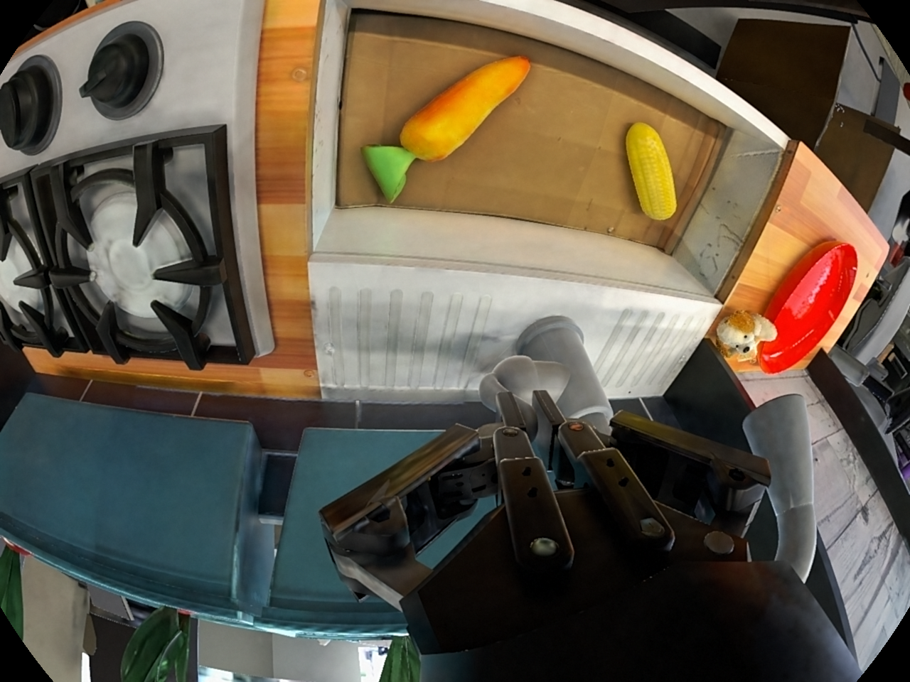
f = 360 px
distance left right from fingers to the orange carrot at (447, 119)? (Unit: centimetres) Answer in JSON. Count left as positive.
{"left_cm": 3.7}
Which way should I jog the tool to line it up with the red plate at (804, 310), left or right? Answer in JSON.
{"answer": "right"}
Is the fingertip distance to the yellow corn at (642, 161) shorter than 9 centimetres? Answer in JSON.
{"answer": false}
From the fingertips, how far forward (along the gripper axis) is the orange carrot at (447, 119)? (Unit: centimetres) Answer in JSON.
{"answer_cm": 7.0}
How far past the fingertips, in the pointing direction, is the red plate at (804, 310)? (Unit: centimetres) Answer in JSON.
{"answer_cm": 12.6}
